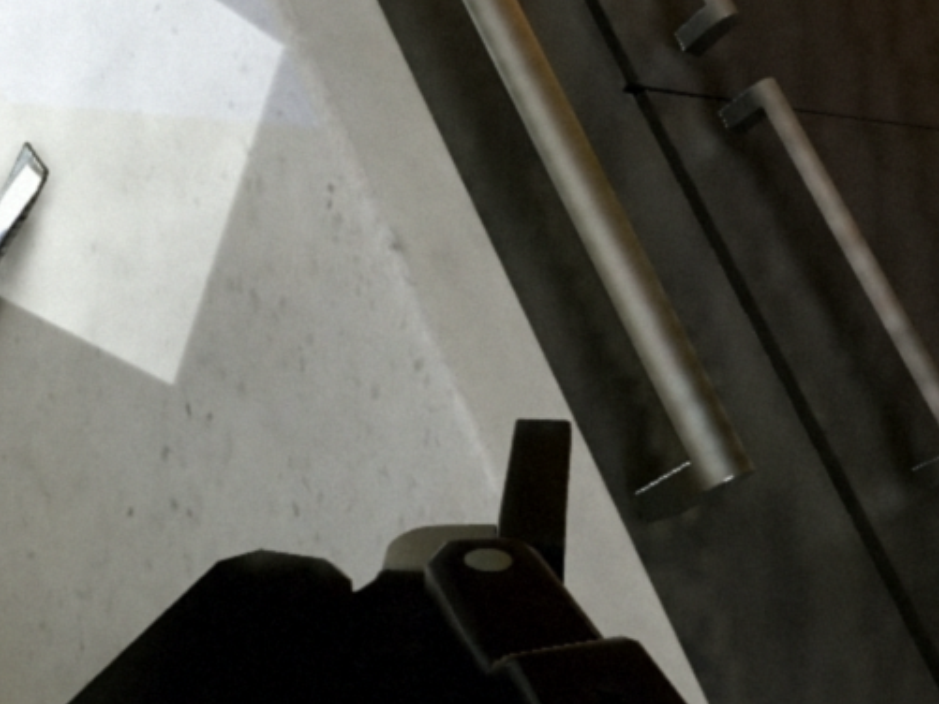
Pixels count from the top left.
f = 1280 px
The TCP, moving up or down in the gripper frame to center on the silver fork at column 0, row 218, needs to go 21 mm down.
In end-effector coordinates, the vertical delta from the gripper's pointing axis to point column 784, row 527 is 118 mm down.
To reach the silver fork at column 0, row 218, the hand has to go left.
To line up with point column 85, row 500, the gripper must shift left.
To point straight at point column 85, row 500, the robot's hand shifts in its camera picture down.
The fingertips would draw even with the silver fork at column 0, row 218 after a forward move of 251 mm.
